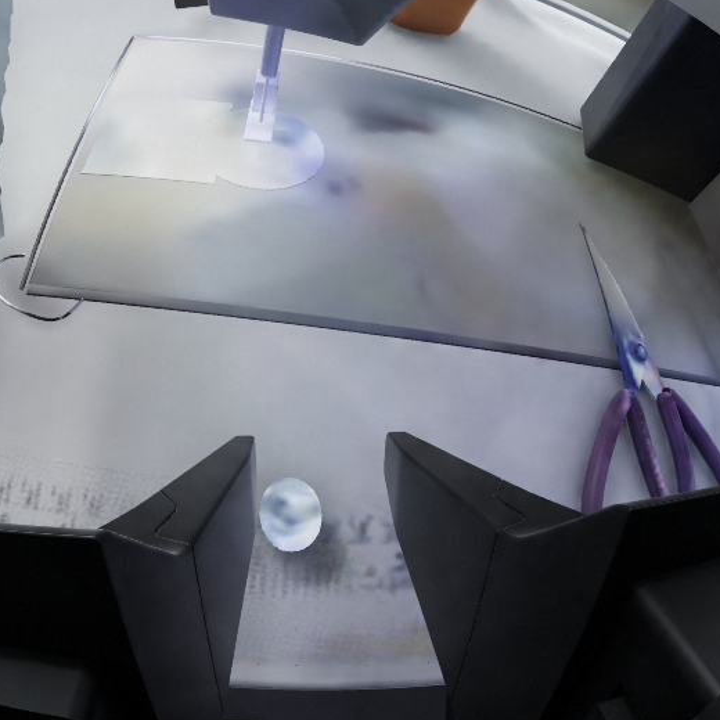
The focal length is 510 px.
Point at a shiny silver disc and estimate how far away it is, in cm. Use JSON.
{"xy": [284, 513], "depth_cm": 14.0}
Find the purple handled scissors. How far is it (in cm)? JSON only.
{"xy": [680, 417], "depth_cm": 18.4}
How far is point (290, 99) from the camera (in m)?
0.225
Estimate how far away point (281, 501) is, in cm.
14.2
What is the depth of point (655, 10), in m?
0.184
